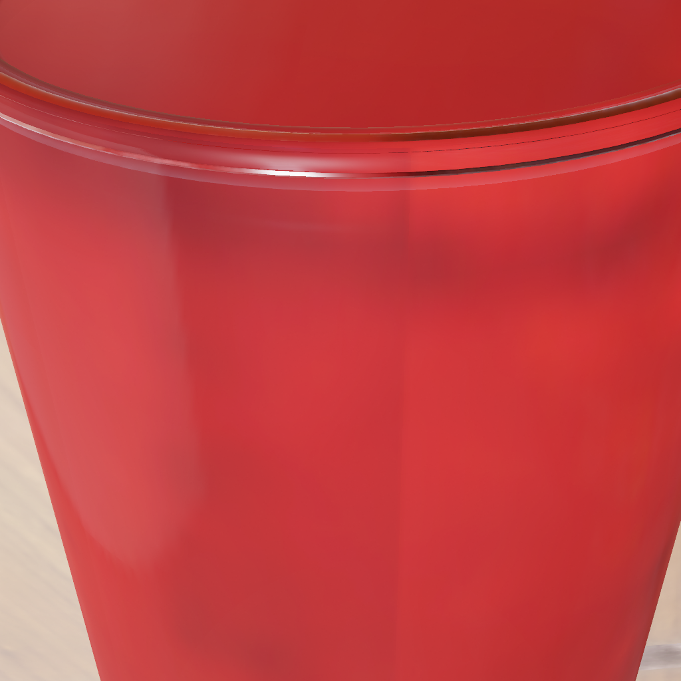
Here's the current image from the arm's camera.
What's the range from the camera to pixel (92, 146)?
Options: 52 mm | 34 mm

34 mm

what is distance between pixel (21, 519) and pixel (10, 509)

4 mm

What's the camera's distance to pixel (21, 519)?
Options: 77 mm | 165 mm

165 mm

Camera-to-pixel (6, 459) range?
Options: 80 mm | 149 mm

149 mm

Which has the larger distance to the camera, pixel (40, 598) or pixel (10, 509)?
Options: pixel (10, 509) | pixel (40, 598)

pixel (40, 598)

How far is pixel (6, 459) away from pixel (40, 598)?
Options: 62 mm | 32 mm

62 mm

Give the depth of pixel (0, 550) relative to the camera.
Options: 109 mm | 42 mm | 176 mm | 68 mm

176 mm

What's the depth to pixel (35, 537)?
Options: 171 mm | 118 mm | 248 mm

171 mm

